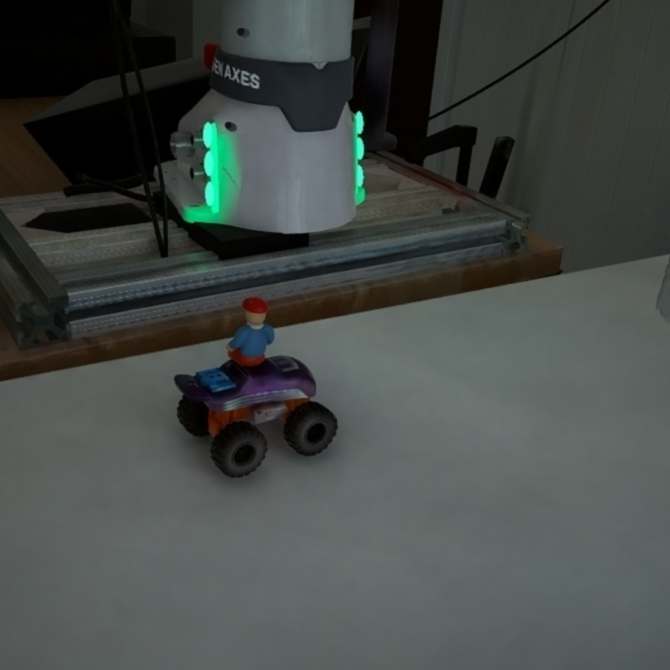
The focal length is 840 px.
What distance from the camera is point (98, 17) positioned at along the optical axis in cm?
141.0

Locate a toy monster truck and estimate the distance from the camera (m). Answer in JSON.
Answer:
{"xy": [311, 422], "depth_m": 0.421}

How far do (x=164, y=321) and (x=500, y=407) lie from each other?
29.6 centimetres

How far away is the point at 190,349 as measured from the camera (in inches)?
20.83

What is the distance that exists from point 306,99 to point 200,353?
0.26 meters

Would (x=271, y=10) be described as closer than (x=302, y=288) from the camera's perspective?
Yes

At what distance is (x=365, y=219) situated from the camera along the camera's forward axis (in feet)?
2.77

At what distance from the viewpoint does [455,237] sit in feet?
2.64

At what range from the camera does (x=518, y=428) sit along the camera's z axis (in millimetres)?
472

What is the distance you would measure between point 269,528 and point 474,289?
0.51 metres

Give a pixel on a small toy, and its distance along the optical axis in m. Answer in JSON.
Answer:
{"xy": [255, 346], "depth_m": 0.409}

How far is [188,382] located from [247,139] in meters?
0.35

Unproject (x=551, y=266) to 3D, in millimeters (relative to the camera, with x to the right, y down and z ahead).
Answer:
(230, -72, 889)

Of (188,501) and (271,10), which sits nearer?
(188,501)

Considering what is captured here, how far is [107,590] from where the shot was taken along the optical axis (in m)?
0.34

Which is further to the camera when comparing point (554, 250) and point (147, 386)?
point (554, 250)

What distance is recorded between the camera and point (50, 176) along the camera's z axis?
97.0 centimetres

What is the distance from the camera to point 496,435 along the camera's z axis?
18.27 inches

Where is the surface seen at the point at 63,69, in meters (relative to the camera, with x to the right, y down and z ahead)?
(-0.426, -0.417, 1.315)
